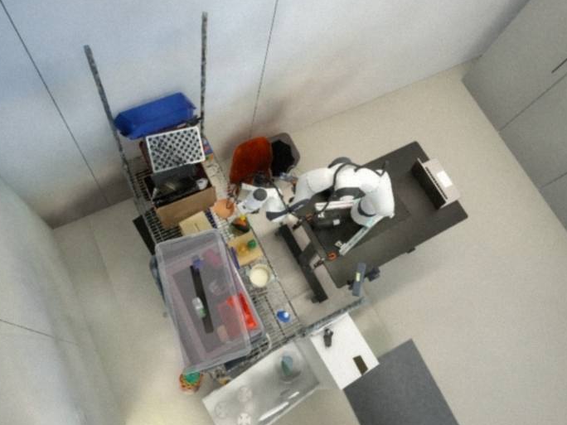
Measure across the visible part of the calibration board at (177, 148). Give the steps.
True size ≈ 29.5 cm
Edge pixels: (149, 154), (201, 143)
Size in pixels = √((201 − 149)² + (154 − 143)²) = 53 px
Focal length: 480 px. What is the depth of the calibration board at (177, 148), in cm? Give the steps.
Depth = focal length × true size / size in pixels = 480 × 29.5 / 53 = 267.2 cm
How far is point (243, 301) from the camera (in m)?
2.303
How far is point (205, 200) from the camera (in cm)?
273.1
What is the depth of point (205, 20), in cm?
204.1
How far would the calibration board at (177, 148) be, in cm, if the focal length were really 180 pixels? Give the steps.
Depth = focal length × true size / size in pixels = 180 × 29.5 / 53 = 100.2 cm
